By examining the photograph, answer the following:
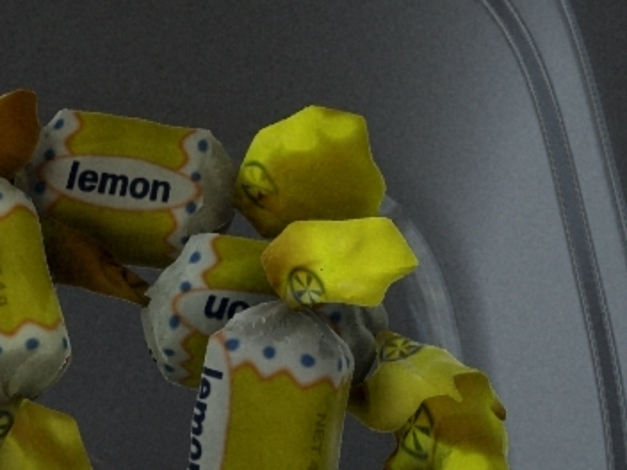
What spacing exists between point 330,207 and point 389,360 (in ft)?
0.066

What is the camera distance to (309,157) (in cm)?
28.6

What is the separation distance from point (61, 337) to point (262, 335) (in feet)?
0.085

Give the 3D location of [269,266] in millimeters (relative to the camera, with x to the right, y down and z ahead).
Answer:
(-5, 3, 267)

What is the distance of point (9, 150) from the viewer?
0.926 feet

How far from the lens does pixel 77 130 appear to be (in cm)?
29.1

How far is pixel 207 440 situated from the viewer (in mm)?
265

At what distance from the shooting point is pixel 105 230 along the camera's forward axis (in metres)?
0.288

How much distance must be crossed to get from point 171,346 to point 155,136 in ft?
0.085

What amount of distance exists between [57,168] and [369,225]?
4.3 cm

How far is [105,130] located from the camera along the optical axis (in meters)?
0.291

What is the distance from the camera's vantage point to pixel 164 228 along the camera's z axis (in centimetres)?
28.7

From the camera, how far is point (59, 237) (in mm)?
286

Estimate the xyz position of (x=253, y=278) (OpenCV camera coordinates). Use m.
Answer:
(-0.007, 0.005, 0.281)

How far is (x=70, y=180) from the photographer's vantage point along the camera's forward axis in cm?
28.8

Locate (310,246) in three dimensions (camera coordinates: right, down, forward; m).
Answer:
(0.000, 0.001, 0.264)
